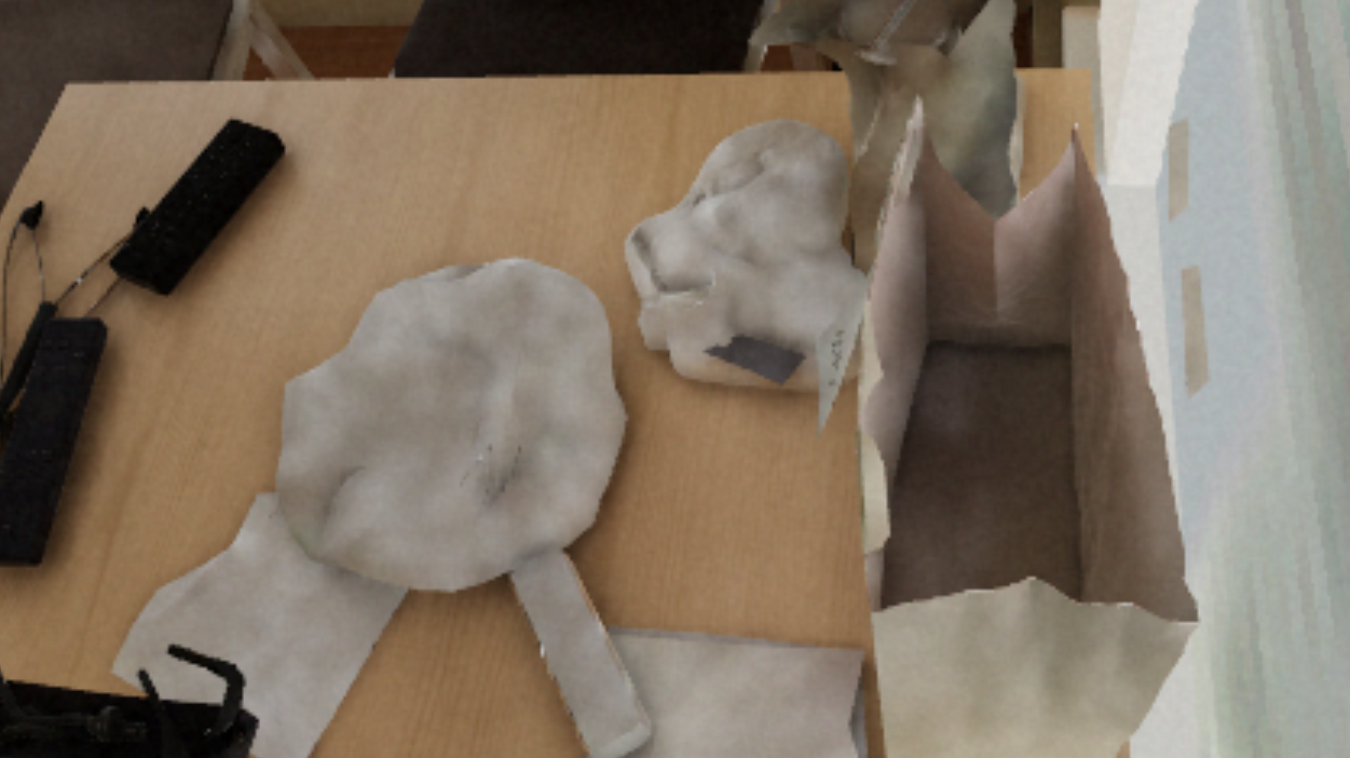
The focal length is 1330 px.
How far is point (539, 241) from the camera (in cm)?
102.0
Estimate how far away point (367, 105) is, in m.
1.14
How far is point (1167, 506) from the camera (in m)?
0.55
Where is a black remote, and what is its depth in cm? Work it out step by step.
Pixel: (192, 192)
Endpoints: (133, 285), (264, 129)
Size in the image = sqrt((264 - 133)**2 + (285 - 129)**2) = 204 px
True size ~ 16.5 cm
Depth = focal length * true size / size in the image = 1330 * 16.5 / 204 = 107.6 cm
